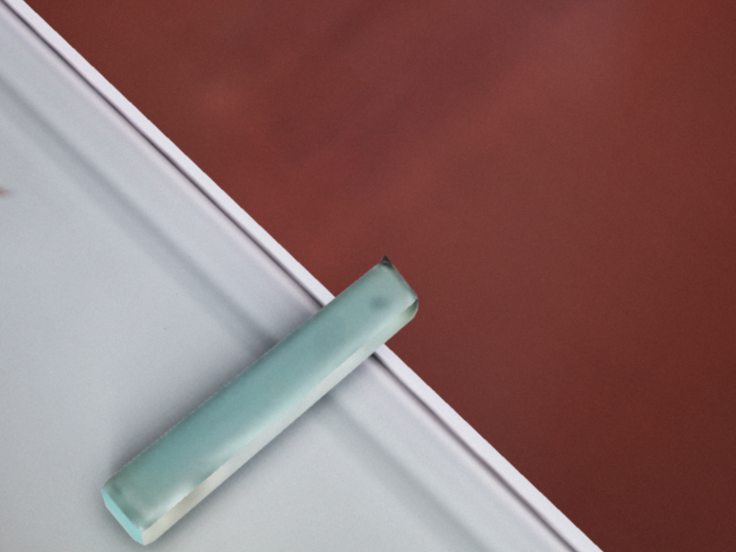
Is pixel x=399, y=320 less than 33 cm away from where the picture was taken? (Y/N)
N
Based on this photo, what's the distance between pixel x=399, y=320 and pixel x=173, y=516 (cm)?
9
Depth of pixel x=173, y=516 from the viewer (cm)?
53
